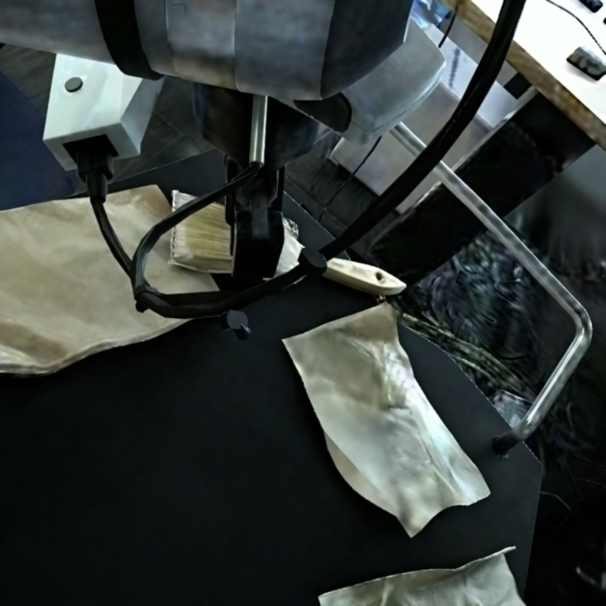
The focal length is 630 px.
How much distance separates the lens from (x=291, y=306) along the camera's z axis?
0.472m

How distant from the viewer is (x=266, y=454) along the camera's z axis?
1.305 feet

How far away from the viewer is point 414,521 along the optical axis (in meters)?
0.398

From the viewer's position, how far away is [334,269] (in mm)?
496

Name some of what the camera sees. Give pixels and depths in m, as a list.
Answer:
- beige paper [394, 440]: 0.449 m

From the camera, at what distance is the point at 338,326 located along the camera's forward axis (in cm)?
47.5

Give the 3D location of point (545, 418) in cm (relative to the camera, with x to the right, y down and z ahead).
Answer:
(66.3, 31.6, 173.4)

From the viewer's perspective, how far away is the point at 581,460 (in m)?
1.687

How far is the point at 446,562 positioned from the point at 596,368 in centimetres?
180.5

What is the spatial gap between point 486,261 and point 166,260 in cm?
171.2

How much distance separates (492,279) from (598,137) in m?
1.000

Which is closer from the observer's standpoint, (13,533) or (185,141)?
(13,533)

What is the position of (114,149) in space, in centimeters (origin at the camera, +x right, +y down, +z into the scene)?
(-8.3, -6.8, 27.9)

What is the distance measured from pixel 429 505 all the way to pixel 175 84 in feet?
4.833

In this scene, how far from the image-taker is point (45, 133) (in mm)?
274

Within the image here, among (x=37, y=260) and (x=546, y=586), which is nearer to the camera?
(x=37, y=260)

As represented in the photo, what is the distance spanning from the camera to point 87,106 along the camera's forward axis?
0.277 metres

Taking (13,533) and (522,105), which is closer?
(13,533)
